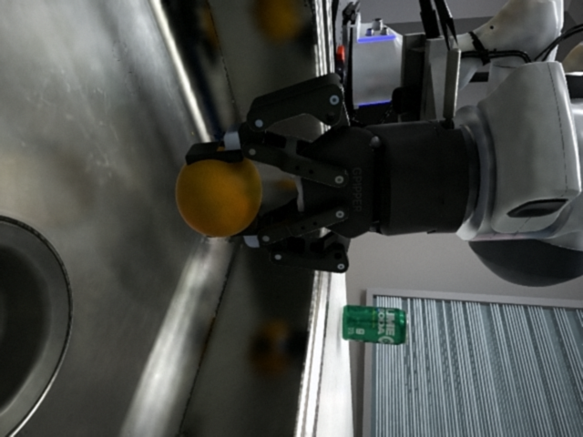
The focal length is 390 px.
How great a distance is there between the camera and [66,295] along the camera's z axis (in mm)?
232

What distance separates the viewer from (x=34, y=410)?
0.691 feet

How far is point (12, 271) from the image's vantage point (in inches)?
8.41

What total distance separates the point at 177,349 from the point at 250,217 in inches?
5.89

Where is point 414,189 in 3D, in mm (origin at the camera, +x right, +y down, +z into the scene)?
(71, -17, 223)

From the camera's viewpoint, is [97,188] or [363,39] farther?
[363,39]

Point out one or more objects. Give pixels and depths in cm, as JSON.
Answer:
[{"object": "green can", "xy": [360, 329], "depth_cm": 60.4}, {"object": "orange ball", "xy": [219, 191], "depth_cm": 24.0}]

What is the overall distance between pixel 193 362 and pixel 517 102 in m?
0.302

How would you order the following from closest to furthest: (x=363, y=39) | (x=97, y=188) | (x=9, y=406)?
(x=9, y=406)
(x=97, y=188)
(x=363, y=39)

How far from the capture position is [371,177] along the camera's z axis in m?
0.247

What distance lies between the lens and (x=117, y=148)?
27.0cm

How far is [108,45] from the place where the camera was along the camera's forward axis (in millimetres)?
255

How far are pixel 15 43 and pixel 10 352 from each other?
0.166m

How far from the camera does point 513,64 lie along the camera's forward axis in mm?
740

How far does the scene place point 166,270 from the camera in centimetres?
33.4

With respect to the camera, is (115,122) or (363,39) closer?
(115,122)

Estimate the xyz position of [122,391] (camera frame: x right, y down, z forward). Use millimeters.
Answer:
(-122, 125, 279)

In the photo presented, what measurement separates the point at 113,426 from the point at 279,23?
33.4cm
